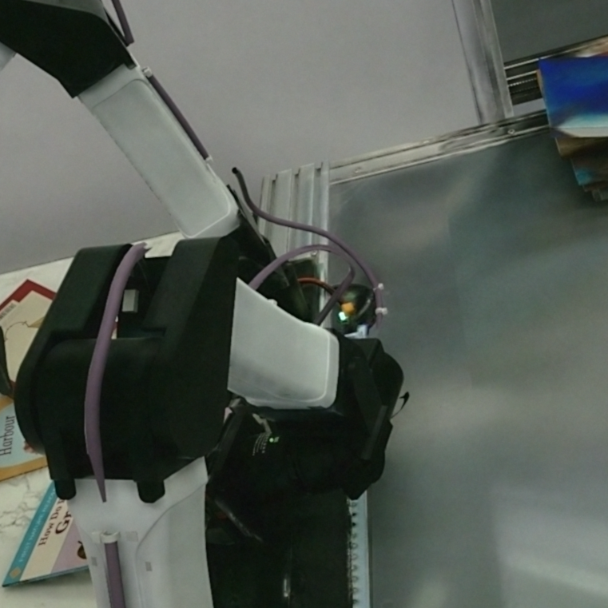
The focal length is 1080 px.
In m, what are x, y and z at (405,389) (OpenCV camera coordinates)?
(0.094, 0.079, 1.003)

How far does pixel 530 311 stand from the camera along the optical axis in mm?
1033

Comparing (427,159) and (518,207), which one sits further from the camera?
(427,159)

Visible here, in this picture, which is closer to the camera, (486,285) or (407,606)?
(407,606)

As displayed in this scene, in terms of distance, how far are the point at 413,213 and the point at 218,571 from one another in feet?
1.595

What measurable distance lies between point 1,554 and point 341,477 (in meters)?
0.390

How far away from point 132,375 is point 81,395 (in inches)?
1.18

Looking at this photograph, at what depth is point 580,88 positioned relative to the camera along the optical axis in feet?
3.723

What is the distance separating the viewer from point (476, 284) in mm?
1089

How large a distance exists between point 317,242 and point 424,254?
151 mm

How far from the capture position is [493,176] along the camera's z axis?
1.226m

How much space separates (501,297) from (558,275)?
0.059 metres

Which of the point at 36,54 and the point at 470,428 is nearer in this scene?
the point at 36,54

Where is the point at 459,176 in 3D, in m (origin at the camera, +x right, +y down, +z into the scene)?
(0.178, -0.145, 1.245)

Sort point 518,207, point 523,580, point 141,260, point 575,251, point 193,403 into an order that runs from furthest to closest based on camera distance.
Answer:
point 518,207 > point 575,251 > point 523,580 > point 141,260 > point 193,403

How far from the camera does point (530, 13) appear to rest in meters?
1.503

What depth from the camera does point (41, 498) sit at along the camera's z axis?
3.417 ft

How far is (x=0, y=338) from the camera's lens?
1.075 metres

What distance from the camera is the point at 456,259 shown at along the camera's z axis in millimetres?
1130

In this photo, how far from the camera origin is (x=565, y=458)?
0.884 metres

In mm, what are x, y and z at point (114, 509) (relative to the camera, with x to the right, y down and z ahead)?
(-96, 104, 542)

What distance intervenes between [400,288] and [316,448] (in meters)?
0.345

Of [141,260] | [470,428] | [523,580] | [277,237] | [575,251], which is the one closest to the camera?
[141,260]
